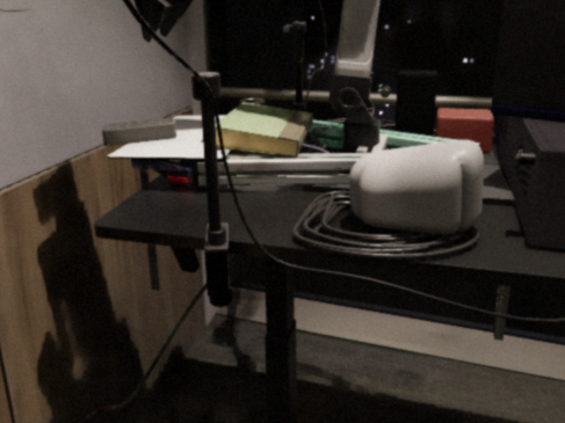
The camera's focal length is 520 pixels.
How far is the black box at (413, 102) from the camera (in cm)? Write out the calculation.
Actual size ≈ 6.6 cm
Endpoints: (396, 102), (434, 103)
Size in pixels = √((434 - 396)² + (103 - 102)²) = 38 px
Depth = focal length · actual size / size in pixels = 520 · 6.6 / 38 = 90.3 cm
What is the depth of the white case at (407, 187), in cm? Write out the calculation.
Actual size ≈ 15.5 cm
Endpoints: (349, 187), (482, 187)
Size in pixels = 482 - 349 = 133 px
Depth = focal length · actual size / size in pixels = 520 · 15.5 / 133 = 60.6 cm
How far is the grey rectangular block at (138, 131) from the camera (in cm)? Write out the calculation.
Actual size ≈ 12.4 cm
Endpoints: (103, 135), (175, 127)
Size in pixels = √((175 - 103)² + (135 - 127)²) = 72 px
Depth = focal length · actual size / size in pixels = 520 · 12.4 / 72 = 89.6 cm
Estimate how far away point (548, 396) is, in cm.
167.8
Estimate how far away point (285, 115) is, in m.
0.959
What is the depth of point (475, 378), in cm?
176.5
